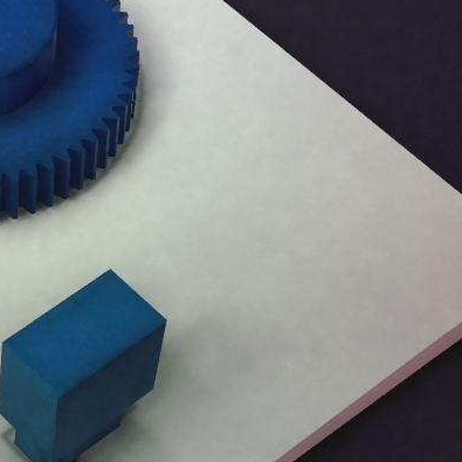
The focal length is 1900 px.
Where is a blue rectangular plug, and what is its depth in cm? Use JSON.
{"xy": [55, 366], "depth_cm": 26.5}
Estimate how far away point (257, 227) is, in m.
0.32
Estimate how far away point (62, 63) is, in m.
0.33
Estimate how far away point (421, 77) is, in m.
0.35
